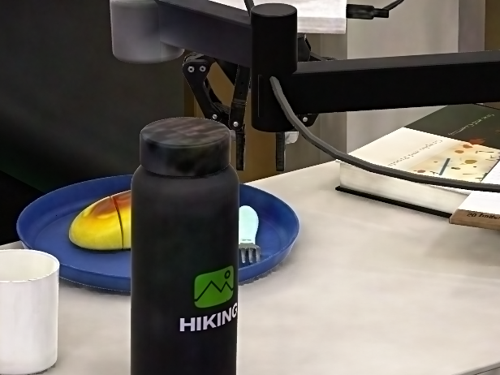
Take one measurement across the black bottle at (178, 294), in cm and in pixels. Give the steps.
Actual size ≈ 8.1 cm
Endpoints: (130, 294), (237, 294)
Size in pixels = 237 - 130 = 107 px
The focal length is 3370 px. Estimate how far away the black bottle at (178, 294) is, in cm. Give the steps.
Distance = focal length × actual size / size in pixels = 3370 × 8.1 / 107 = 255.1 cm
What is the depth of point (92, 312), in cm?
279.1
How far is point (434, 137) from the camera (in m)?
3.116
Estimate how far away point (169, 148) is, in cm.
249.5
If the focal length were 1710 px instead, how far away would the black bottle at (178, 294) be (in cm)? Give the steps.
Distance = focal length × actual size / size in pixels = 1710 × 8.1 / 107 = 129.4 cm
